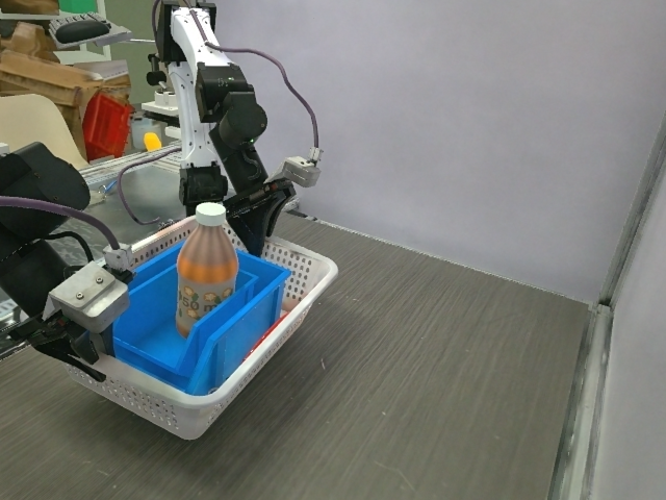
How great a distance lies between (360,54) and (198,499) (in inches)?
35.37

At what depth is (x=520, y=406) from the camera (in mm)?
698

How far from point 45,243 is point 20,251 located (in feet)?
0.073

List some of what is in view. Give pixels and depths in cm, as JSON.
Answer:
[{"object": "white plastic basket", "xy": [189, 414], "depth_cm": 53.3}]

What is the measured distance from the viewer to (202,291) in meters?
0.662

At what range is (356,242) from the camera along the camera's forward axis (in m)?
1.116

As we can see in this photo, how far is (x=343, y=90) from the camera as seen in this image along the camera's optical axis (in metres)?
1.141

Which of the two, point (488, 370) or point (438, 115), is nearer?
point (488, 370)

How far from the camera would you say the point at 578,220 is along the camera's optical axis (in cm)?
99.7

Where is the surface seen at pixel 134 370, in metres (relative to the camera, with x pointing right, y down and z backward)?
(-0.202, 0.123, -0.521)

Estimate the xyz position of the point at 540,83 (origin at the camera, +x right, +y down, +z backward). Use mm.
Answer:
(382, -306, -941)

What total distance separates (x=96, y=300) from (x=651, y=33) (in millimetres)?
915

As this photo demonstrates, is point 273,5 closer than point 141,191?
Yes

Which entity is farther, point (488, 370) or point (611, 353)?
point (611, 353)

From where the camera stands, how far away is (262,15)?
1172 mm

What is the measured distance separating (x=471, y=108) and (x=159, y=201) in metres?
0.744

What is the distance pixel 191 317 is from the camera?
2.245ft

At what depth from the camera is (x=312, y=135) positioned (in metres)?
1.225
